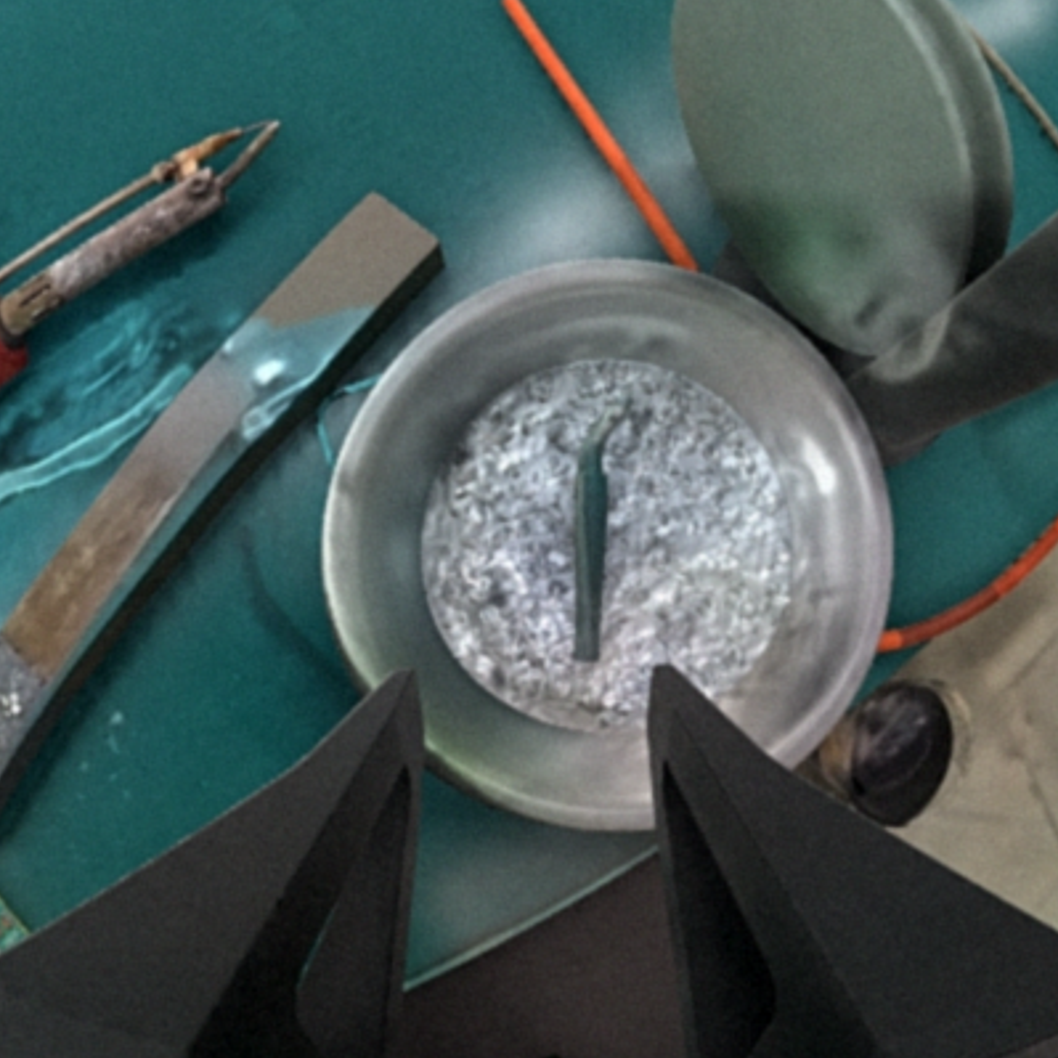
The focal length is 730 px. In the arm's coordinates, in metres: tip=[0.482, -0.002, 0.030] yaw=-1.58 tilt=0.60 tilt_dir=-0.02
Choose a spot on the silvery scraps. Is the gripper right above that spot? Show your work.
Silvery scraps: at (505, 523)
Going straight down, the gripper lands at: (533, 650)
Offset right in the picture ~ -0.007 m
Offset up in the picture ~ 0.033 m
Picture right, in the arm's axes = (cos(yaw), sin(yaw)) = (cos(-1.58), sin(-1.58)) = (-0.009, -1.000)
Picture up, in the arm's axes = (-sin(yaw), cos(yaw)) = (1.000, -0.009)
Move = offset right * picture right + offset up * picture up = -0.007 * (-0.009, -1.000) + 0.033 * (1.000, -0.009) = (0.033, 0.007) m
Target = tip + move = (0.482, -0.002) + (0.033, 0.007) = (0.515, 0.005) m
Distance to move = sqrt(0.033**2 + 0.007**2) = 0.034 m
Lined up (within 0.02 m)? 0.034 >= 0.02, so no
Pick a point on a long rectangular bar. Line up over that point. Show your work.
Long rectangular bar: at (96, 579)
Going straight down, the gripper lands at: (533, 650)
Offset right in the picture ~ -0.120 m
Offset up in the picture ~ 0.017 m
Picture right, in the arm's axes = (cos(yaw), sin(yaw)) = (cos(-1.58), sin(-1.58)) = (-0.009, -1.000)
Picture up, in the arm's axes = (-sin(yaw), cos(yaw)) = (1.000, -0.009)
Move = offset right * picture right + offset up * picture up = -0.120 * (-0.009, -1.000) + 0.017 * (1.000, -0.009) = (0.018, 0.120) m
Target = tip + move = (0.482, -0.002) + (0.018, 0.120) = (0.500, 0.118) m
Distance to move = sqrt(0.018**2 + 0.120**2) = 0.121 m
Lined up already (within 0.02 m)? 0.121 >= 0.02, so no
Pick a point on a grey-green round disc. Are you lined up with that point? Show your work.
Grey-green round disc: at (879, 141)
Going straight down, the gripper lands at: (533, 650)
Offset right in the picture ~ 0.069 m
Offset up in the picture ~ 0.099 m
Picture right, in the arm's axes = (cos(yaw), sin(yaw)) = (cos(-1.58), sin(-1.58)) = (-0.009, -1.000)
Picture up, in the arm's axes = (-sin(yaw), cos(yaw)) = (1.000, -0.009)
Move = offset right * picture right + offset up * picture up = 0.069 * (-0.009, -1.000) + 0.099 * (1.000, -0.009) = (0.098, -0.070) m
Target = tip + move = (0.482, -0.002) + (0.098, -0.070) = (0.580, -0.072) m
Distance to move = sqrt(0.098**2 + (-0.070)**2) = 0.120 m
Lined up (within 0.02 m)? 0.120 >= 0.02, so no
